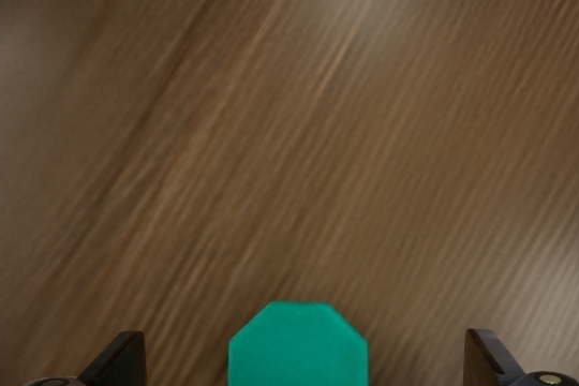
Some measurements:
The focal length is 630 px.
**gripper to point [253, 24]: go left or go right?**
Left

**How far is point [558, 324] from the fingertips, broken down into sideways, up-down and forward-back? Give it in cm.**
Right: 8.4 cm; up: 0.0 cm; forward: 2.6 cm

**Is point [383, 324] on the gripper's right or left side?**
Right

